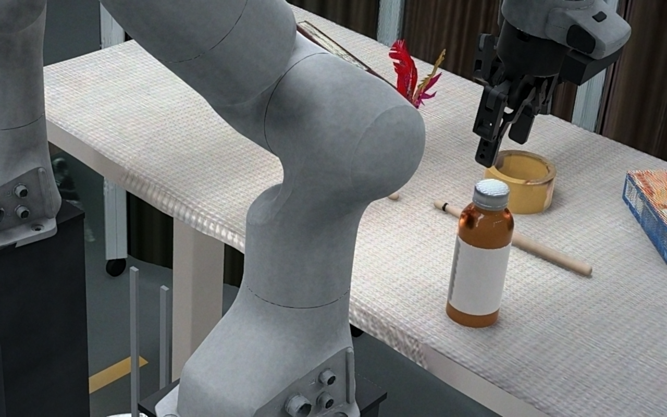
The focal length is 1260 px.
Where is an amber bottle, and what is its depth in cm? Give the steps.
Position in the image: (492, 245)
Edges: (452, 261), (506, 270)
Span in pixels = √((506 - 452)² + (270 - 261)²) = 55 px
Actual span ≈ 6.3 cm
Distance from the camera = focal length · actual span / span in pixels = 1260 · 6.3 / 55 = 144.3 cm
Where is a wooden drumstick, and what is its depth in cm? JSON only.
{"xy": [539, 248], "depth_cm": 162.2}
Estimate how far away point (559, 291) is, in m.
1.559
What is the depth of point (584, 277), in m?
1.591
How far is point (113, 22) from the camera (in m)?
2.546
